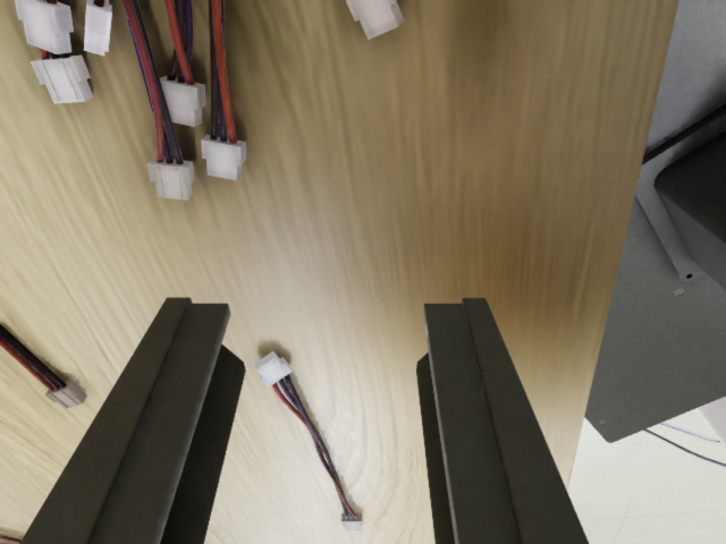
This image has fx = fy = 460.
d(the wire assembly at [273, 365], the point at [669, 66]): 442 mm.
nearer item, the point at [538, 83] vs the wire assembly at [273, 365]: The point at [538, 83].
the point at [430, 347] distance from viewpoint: 81 mm.
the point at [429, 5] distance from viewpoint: 101 mm.
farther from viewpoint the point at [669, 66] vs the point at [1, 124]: The point at [669, 66].
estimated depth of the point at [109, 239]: 135 mm.
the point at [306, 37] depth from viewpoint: 105 mm.
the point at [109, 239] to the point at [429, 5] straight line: 108 mm.
